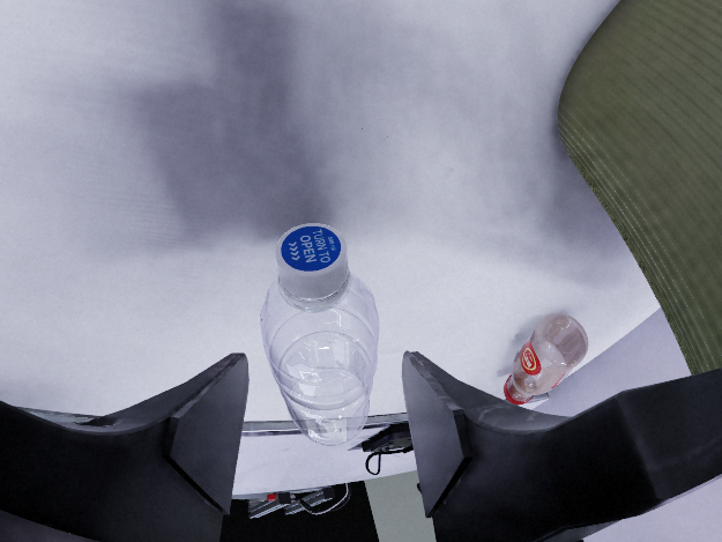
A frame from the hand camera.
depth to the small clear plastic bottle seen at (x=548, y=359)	0.343 m.
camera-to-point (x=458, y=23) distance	0.132 m.
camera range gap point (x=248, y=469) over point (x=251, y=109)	0.451 m.
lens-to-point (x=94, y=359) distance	0.249 m.
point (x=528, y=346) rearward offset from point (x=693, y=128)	0.270 m.
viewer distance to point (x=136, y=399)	0.313 m.
